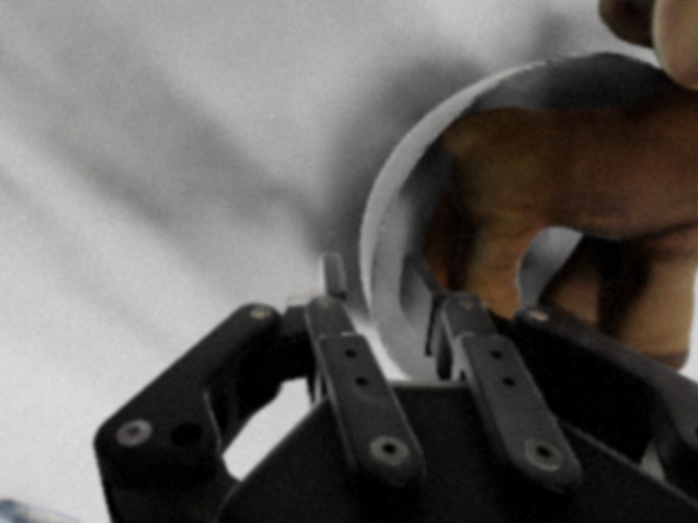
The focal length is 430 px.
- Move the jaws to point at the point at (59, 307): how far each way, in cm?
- Jog 15 cm to the left and 4 cm down.
